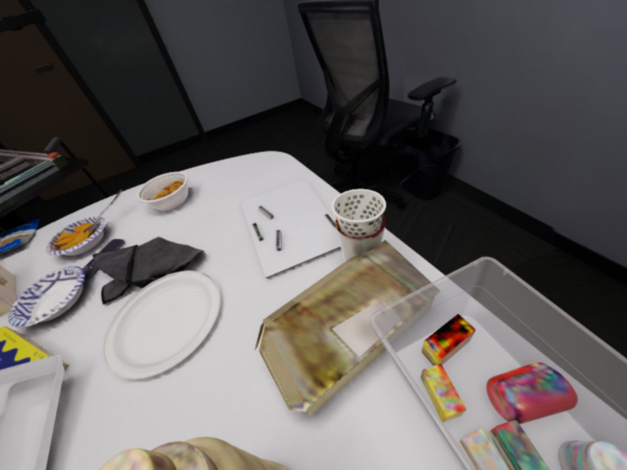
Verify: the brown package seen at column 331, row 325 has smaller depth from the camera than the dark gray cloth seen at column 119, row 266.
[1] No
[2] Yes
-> 2
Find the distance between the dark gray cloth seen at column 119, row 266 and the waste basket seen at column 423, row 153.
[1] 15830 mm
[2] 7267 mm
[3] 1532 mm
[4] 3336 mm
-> 3
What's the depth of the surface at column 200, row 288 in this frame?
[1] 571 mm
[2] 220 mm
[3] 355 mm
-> 1
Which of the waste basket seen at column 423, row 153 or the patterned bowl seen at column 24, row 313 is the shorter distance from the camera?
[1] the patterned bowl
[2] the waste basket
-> 1
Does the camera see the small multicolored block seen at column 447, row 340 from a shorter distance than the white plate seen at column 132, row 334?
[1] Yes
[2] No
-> 1
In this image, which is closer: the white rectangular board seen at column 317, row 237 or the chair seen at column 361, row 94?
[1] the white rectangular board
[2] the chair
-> 1
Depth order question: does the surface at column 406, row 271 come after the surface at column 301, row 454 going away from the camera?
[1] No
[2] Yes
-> 2
